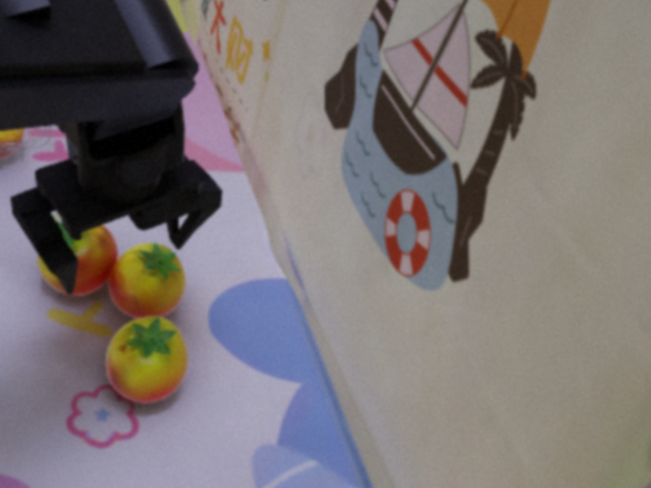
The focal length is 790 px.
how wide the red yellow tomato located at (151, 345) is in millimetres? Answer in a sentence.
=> That'd be about 66 mm.
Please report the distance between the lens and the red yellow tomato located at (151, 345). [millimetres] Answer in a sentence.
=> Its depth is about 655 mm.
